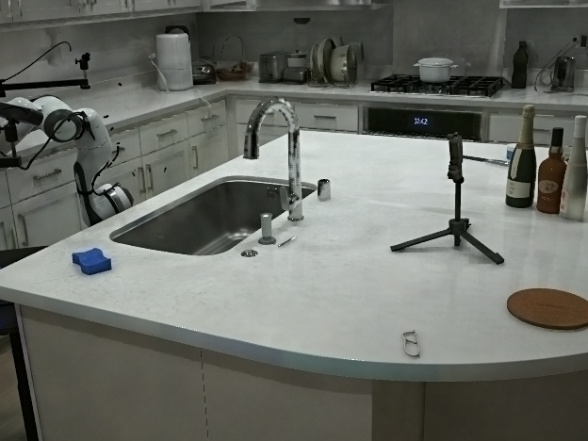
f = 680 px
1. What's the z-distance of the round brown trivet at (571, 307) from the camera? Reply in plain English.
The depth of the round brown trivet at (571, 307) is 1.48 m.
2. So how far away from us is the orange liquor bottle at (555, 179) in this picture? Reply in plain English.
From the lens, the orange liquor bottle at (555, 179) is about 2.03 m away.
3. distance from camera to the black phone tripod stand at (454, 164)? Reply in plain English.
The estimated depth of the black phone tripod stand at (454, 164) from the camera is 1.74 m.
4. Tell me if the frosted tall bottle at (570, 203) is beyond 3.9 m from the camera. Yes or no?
no
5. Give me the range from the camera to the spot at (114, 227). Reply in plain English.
Seen from the camera, the spot at (114, 227) lies at a depth of 2.08 m.
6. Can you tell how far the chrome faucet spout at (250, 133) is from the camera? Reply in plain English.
The chrome faucet spout at (250, 133) sits 1.84 m from the camera.
